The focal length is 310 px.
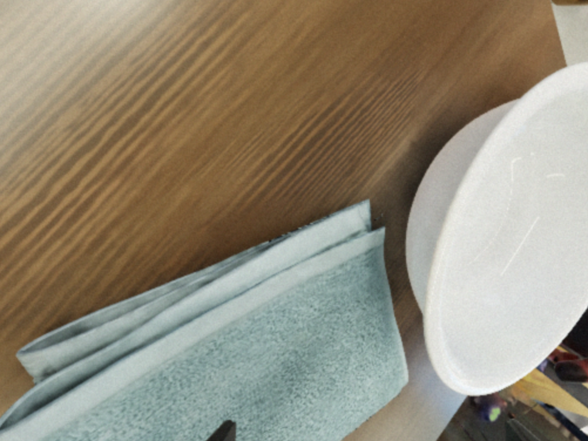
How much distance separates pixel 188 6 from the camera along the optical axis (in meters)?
0.125

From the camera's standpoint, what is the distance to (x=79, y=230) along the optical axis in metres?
0.148

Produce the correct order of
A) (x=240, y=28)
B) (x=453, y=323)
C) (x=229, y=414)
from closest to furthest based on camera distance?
1. (x=240, y=28)
2. (x=229, y=414)
3. (x=453, y=323)

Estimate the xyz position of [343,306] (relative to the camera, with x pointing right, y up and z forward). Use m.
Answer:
(0.033, -0.050, 0.190)

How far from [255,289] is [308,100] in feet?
0.316

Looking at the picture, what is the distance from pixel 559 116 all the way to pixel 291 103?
0.183 metres

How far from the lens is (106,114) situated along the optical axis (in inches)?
5.25

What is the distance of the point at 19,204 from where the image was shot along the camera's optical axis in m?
0.138

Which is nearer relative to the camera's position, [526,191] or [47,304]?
[47,304]

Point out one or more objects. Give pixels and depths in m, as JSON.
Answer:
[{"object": "folded towel", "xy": [279, 340], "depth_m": 0.182}, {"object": "white bowl", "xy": [511, 184], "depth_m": 0.228}]

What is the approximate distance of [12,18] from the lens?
115 millimetres

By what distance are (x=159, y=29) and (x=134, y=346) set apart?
0.416 feet

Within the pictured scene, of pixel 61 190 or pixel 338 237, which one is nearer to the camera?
pixel 61 190

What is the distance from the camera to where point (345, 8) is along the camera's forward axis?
142 millimetres

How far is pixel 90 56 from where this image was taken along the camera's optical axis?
0.125m

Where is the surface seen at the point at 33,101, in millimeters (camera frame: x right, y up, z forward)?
(-88, 43, 126)

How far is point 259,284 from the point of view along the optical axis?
0.524ft

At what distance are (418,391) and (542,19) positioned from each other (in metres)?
0.330
